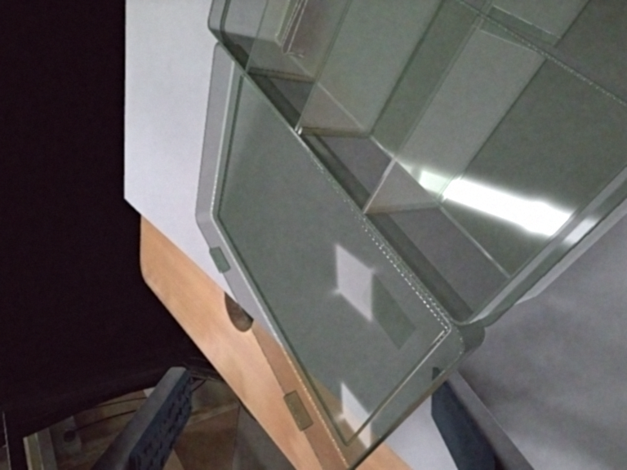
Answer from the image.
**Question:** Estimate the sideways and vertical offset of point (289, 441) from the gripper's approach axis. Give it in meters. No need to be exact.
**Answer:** left 0.02 m / down 0.11 m

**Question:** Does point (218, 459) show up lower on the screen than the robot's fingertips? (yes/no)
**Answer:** yes

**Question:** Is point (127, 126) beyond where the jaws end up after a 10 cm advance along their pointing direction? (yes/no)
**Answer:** yes

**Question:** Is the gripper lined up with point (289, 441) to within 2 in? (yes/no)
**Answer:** no

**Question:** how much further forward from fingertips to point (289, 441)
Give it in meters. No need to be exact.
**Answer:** around 0.13 m

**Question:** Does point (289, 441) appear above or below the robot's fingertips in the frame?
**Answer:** below

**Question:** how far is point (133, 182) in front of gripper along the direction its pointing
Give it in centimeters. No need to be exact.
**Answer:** around 32 cm

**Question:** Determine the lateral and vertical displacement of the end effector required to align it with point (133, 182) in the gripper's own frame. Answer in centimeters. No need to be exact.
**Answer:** left 20 cm / up 8 cm

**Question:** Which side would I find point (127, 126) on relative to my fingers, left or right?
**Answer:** left

